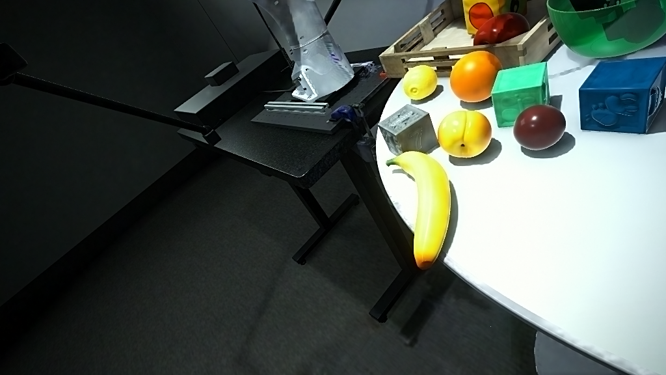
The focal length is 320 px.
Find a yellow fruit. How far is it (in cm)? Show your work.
Pixel: (469, 143)
Edge pixels: (464, 110), (464, 157)
Size in pixels = 157 - 110 = 47 px
Actual size ≈ 5.7 cm
Depth = focal length · actual size / size in pixels = 320 · 5.7 / 47 = 38.8 cm
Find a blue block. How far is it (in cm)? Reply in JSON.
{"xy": [640, 87], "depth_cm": 30.0}
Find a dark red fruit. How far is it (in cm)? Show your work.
Pixel: (546, 123)
Edge pixels: (539, 104), (539, 149)
Size in pixels = 149 - 104 = 45 px
Actual size ≈ 4.8 cm
Depth = focal length · actual size / size in pixels = 320 · 4.8 / 45 = 34.1 cm
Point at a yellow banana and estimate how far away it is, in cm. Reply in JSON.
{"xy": [428, 241], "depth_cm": 32.5}
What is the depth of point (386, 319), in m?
1.472
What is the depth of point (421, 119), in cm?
43.6
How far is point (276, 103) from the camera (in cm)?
105.5
